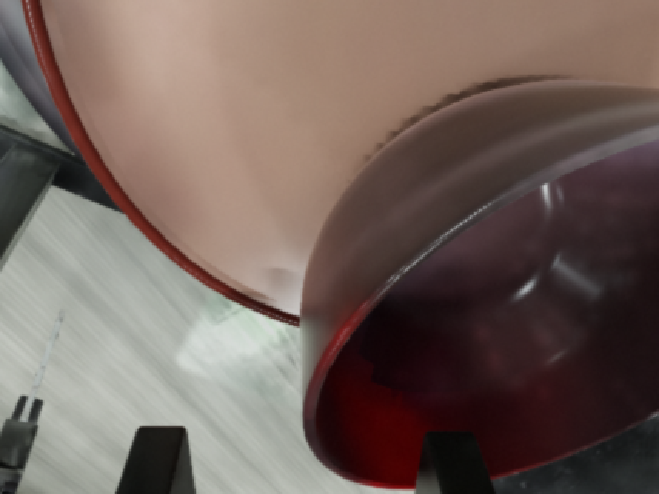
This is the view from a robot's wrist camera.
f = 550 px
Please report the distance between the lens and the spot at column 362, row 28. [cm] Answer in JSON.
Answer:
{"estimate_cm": 12.6}
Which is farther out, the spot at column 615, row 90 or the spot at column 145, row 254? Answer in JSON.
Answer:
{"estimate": "spot at column 145, row 254"}
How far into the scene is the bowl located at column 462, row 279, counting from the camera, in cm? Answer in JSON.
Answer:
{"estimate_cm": 16.3}
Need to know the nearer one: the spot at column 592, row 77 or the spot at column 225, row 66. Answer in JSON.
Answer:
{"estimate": "spot at column 225, row 66"}
